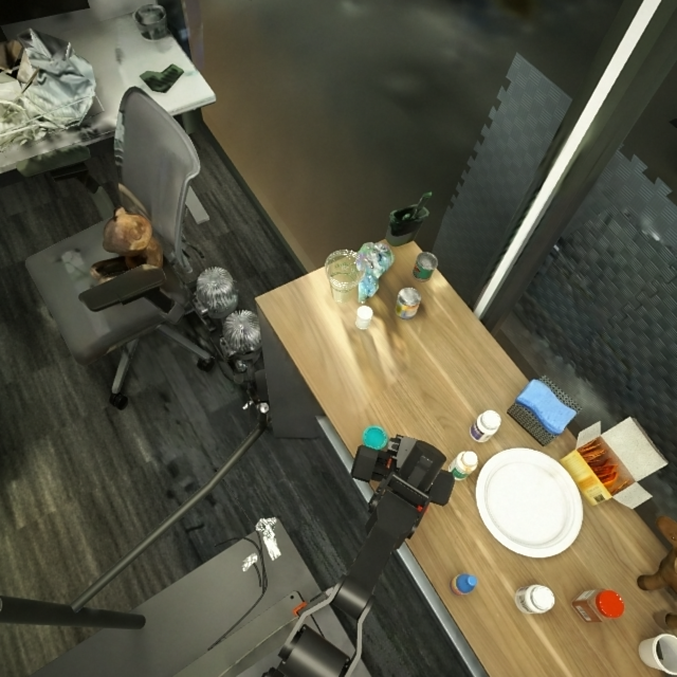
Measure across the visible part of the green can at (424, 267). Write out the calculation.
Real span ≈ 7.5 cm
Opposite edges: (420, 281), (429, 252)
Span in pixels = √((429 - 420)² + (281 - 252)²) = 30 px
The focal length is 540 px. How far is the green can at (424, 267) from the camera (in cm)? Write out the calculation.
Distance from the camera = focal length · real span / span in pixels = 540 · 7.5 / 30 = 135.0 cm
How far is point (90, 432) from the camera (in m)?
2.208
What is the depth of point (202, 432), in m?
2.239
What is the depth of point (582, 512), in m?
1.095
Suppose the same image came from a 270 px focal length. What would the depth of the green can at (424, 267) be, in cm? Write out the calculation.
Distance from the camera = focal length · real span / span in pixels = 270 · 7.5 / 30 = 67.5 cm
